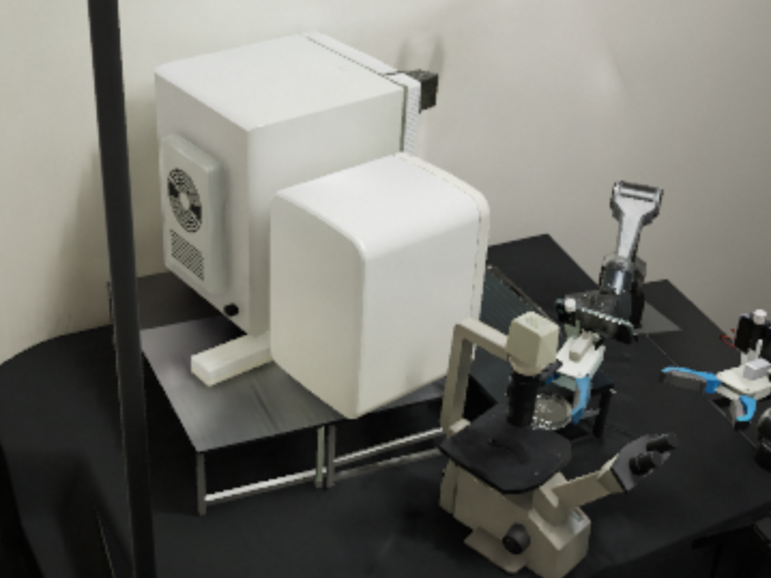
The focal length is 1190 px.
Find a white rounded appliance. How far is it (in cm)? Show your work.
Position in the image: (381, 310)
Edge pixels: (380, 159), (380, 408)
Size in the image = 408 - 159 = 249 px
Real size: about 45.0 cm
Depth = focal length * real size / size in the image = 1190 * 45.0 / 249 = 215.1 cm
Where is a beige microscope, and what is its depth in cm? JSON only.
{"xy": [507, 480], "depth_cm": 199.6}
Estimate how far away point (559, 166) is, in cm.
296.8
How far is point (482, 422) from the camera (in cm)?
212.1
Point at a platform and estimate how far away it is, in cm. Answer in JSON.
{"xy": [185, 319], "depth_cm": 240.0}
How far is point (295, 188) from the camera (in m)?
2.075
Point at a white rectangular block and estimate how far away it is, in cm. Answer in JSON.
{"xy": [226, 359], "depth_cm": 222.5}
